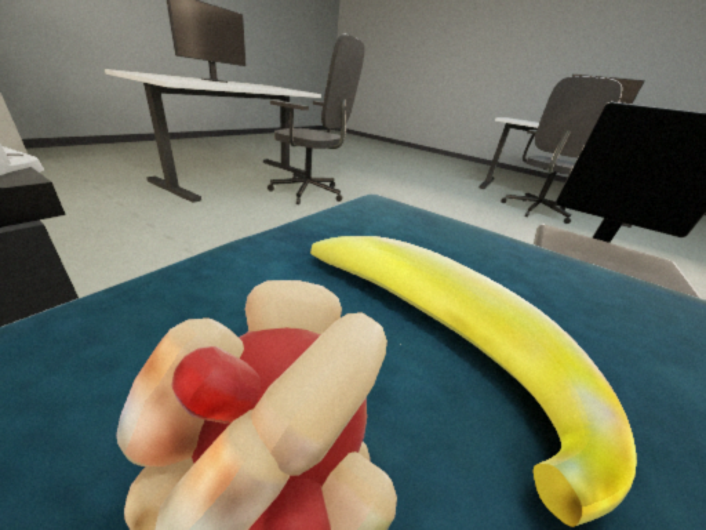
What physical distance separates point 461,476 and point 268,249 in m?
0.176

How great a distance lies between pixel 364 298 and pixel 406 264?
35 mm

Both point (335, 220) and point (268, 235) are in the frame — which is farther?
point (335, 220)

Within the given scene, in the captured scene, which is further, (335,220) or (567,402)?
(335,220)

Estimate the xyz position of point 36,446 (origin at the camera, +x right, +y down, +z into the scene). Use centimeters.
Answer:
(-10.2, 5.9, 9.4)

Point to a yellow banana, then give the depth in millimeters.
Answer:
[582, 389], 106 millimeters

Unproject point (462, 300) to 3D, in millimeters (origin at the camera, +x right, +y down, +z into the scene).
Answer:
(55, 18, 146)

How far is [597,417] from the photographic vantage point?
9.9 centimetres

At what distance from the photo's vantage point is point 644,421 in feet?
0.426

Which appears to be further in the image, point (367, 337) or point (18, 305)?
point (18, 305)

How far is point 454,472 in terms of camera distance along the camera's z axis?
102 mm

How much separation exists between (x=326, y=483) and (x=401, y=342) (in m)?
0.097

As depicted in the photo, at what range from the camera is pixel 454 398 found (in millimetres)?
128

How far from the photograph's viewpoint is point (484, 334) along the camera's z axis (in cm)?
13.8

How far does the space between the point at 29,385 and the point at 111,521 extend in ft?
0.221

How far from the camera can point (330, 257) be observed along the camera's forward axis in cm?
19.4

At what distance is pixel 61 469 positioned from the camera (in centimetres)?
9.0

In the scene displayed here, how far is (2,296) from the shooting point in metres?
0.208
